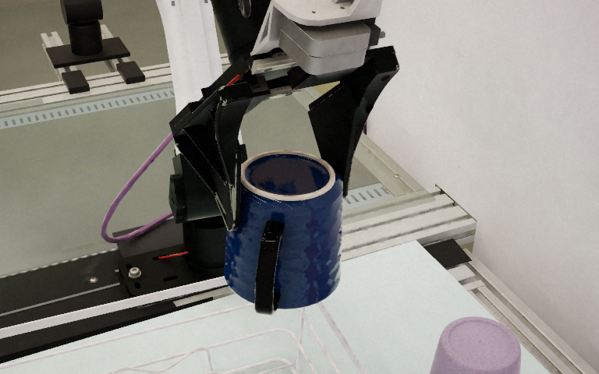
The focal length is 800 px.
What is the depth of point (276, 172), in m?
0.582
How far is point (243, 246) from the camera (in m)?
0.570
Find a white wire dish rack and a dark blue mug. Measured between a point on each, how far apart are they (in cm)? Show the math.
White wire dish rack: pixel (12, 330), depth ≈ 63.7 cm
Dark blue mug: pixel (307, 195), depth ≈ 55.0 cm
Difference in the image plane ≈ 25.9 cm
Depth difference = 63.7 - 55.0 = 8.7 cm
Total distance = √(difference in the image plane² + depth difference²) = √(25.9² + 8.7²) = 27.3 cm
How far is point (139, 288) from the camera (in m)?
0.832
